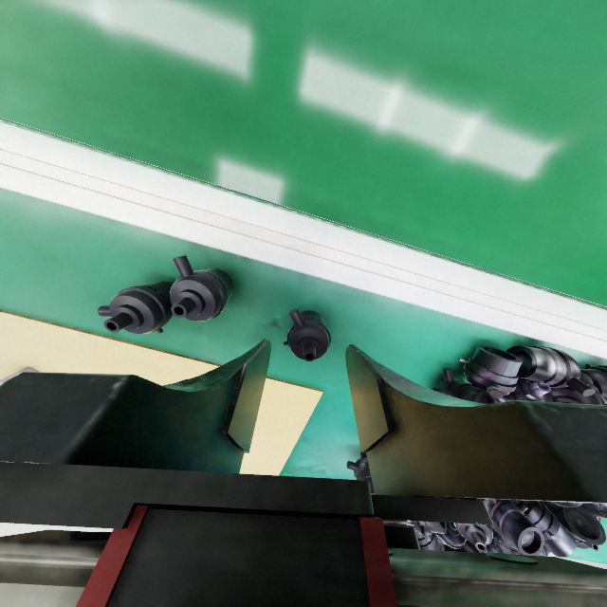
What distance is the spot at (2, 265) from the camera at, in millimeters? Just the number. 154
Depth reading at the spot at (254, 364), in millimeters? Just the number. 101
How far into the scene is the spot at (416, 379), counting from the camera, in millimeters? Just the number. 193
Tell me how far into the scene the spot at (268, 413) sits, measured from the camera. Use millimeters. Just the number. 213
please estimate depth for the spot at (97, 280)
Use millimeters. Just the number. 158
